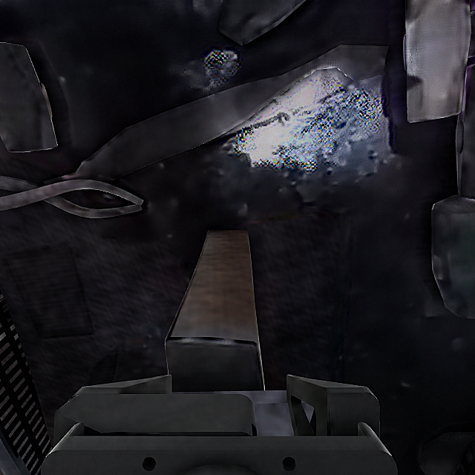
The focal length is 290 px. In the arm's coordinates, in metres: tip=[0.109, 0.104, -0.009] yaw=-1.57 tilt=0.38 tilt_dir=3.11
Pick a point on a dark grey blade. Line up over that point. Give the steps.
Dark grey blade: pixel (136, 139)
Going straight down, the gripper lands at: (230, 367)
Offset right in the image ≈ -0.129 m
Offset up in the image ≈ 0.140 m
Image right, in the arm's axes = (cos(yaw), sin(yaw)) = (cos(-1.57), sin(-1.57)) = (0.001, -1.000)
Image up, in the arm's axes = (-sin(yaw), cos(yaw)) = (1.000, 0.001)
Move = offset right × image right + offset up × image up = -0.129 × (0.001, -1.000) + 0.140 × (1.000, 0.001) = (0.140, 0.129) m
New position = tip + move = (0.109, 0.104) + (0.140, 0.129) = (0.249, 0.233) m
Distance to move = √(0.140² + 0.129²) = 0.190 m
Lined up before the move (within 0.02 m)? 0.190 ≥ 0.02, so no
